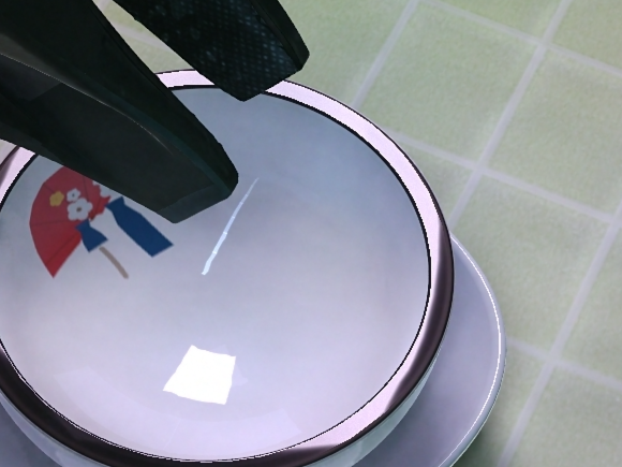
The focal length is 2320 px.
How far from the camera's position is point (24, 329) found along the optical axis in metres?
0.55

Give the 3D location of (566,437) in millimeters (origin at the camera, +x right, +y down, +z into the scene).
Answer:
(64, 51, 580)

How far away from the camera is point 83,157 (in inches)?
17.99

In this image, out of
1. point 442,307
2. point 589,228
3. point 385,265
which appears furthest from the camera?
point 589,228

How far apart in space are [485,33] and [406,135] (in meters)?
0.04

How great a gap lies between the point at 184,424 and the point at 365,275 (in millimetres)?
57

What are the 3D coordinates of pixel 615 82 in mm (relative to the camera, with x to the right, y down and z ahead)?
(84, -42, 642)

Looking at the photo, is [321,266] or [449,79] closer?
[321,266]

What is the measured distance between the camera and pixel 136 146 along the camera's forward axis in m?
0.45

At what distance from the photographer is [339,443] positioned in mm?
507

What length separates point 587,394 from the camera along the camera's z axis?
586 millimetres

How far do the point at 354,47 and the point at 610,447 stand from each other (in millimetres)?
139

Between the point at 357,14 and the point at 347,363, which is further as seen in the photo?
the point at 357,14

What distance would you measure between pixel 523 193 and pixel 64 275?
0.13m

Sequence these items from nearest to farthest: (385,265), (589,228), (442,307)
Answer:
(442,307) < (385,265) < (589,228)

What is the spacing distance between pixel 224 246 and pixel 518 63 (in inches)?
4.47

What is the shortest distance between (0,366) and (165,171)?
0.285ft

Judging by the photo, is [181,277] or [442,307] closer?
[442,307]

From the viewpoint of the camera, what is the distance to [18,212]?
54.9 cm

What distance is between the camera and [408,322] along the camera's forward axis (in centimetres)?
54.7

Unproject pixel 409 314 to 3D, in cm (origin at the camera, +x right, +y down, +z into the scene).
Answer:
(2.3, 1.9, 54.8)

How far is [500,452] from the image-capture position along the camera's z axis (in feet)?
1.89

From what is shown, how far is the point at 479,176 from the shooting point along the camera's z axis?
62.2cm
